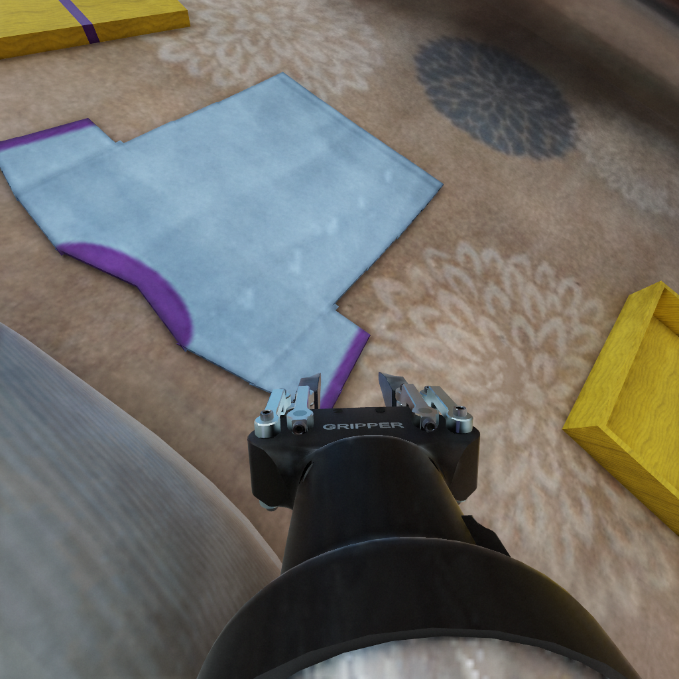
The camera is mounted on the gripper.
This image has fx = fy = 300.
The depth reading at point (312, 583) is 4.0 cm.
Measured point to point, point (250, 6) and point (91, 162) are 46.4 cm apart.
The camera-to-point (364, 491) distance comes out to 6.8 cm.
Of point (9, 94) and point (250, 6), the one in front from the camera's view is point (9, 94).
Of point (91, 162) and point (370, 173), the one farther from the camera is point (370, 173).
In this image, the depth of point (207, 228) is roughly 34.9 cm.
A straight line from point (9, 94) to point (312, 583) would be 61.4 cm long.
